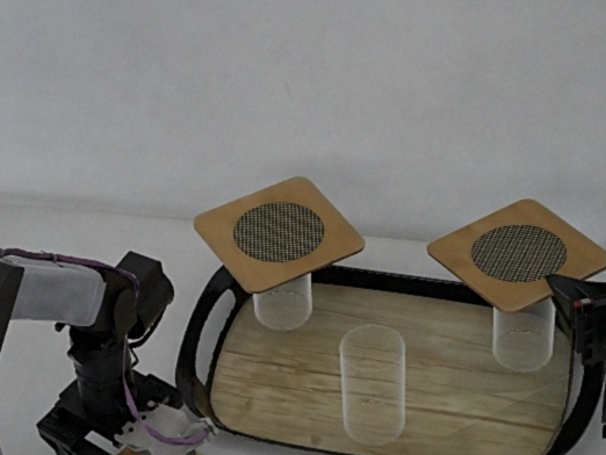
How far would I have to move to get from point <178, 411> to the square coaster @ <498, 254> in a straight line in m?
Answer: Best guess: 0.39 m.
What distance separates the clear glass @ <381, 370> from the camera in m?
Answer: I'd say 2.07 m.
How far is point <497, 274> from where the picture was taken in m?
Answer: 2.13 m.
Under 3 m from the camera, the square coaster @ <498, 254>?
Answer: Yes
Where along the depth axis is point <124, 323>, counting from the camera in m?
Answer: 1.96 m.
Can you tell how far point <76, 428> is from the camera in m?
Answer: Looks like 2.07 m.
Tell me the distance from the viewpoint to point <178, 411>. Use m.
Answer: Its depth is about 2.04 m.
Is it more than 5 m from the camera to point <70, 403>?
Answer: No
